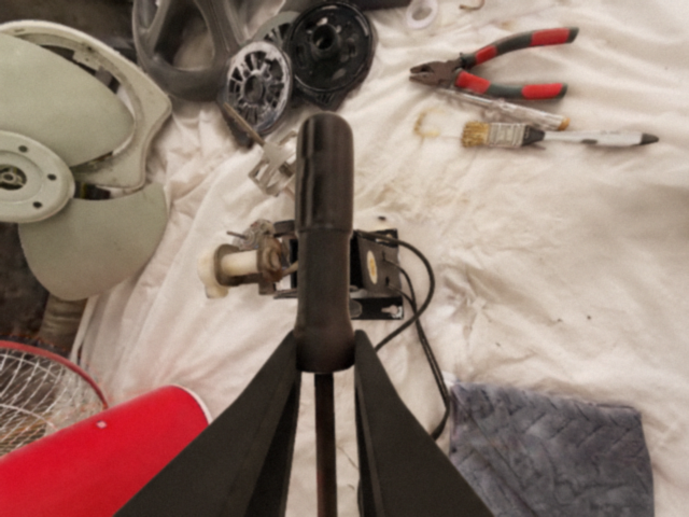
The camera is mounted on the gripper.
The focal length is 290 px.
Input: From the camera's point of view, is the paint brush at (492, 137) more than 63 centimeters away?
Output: no
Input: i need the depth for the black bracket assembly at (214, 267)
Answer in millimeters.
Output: 200 millimeters
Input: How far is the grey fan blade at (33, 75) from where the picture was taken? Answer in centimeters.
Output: 38.5 centimeters
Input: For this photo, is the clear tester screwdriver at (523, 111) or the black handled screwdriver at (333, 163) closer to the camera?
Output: the black handled screwdriver
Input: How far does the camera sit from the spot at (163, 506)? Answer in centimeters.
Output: 3.9 centimeters
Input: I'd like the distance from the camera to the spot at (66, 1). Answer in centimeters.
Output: 46.3 centimeters
